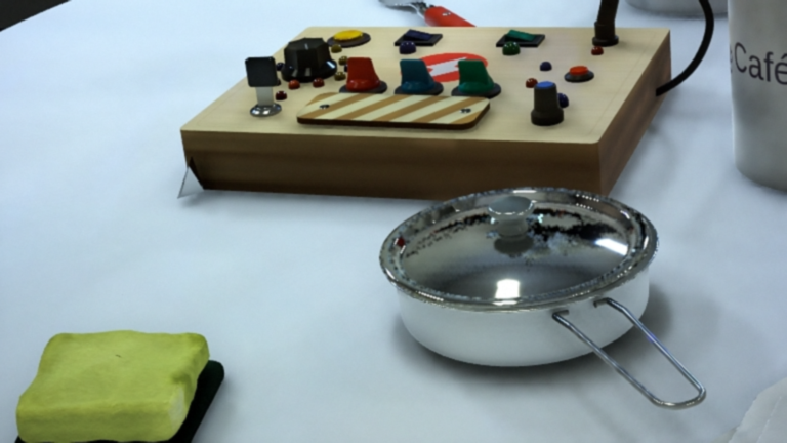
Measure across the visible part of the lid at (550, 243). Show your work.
Actual size ~ 9.7 cm
Edges: (379, 259), (651, 235)
Size in pixels = sqrt((651 - 379)**2 + (259 - 235)**2) = 273 px
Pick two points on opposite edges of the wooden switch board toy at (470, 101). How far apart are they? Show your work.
Actual size ~ 21.5 cm
Edges: (203, 108), (664, 96)
Size in pixels = sqrt((664 - 203)**2 + (108 - 96)**2) = 461 px
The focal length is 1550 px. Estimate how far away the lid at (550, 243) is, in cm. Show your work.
Depth = focal length * actual size / size in pixels = 1550 * 9.7 / 273 = 55.1 cm
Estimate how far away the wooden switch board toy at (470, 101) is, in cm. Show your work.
Depth = focal length * actual size / size in pixels = 1550 * 21.5 / 461 = 72.3 cm
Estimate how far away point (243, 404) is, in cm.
53.1
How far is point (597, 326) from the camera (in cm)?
52.6
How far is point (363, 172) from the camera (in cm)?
67.6
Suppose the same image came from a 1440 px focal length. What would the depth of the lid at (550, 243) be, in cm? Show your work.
Depth = focal length * actual size / size in pixels = 1440 * 9.7 / 273 = 51.2 cm
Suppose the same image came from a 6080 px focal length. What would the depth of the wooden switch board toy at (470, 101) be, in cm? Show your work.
Depth = focal length * actual size / size in pixels = 6080 * 21.5 / 461 = 283.6 cm
